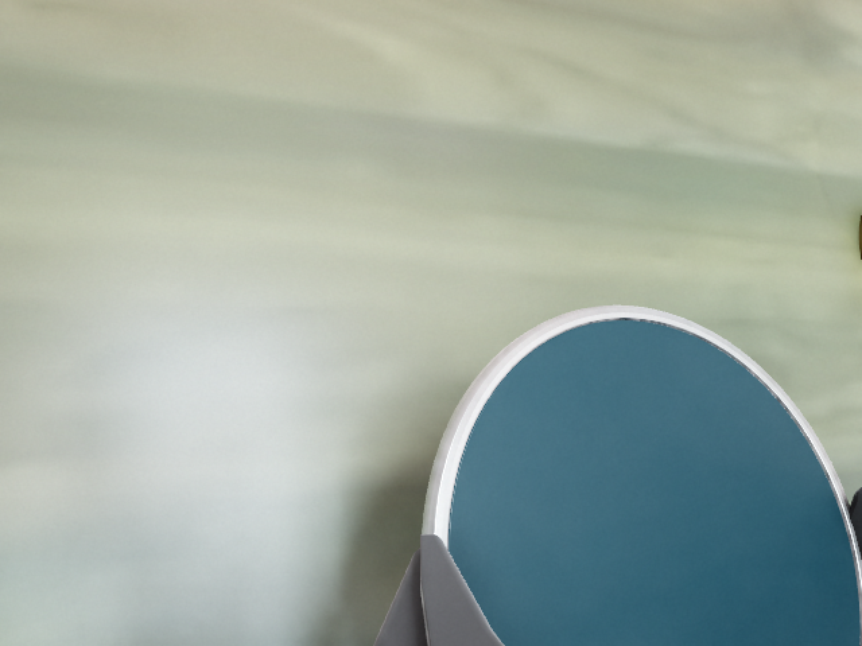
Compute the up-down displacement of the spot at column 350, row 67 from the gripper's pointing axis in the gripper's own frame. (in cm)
7.6 cm up

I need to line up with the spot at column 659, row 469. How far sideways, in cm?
4.9 cm to the right

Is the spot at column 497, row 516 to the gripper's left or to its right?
right

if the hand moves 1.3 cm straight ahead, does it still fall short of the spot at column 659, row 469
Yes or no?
yes

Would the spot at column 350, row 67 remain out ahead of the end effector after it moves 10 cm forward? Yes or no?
yes

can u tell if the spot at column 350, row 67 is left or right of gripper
left

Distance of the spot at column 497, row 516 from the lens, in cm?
11.7 cm

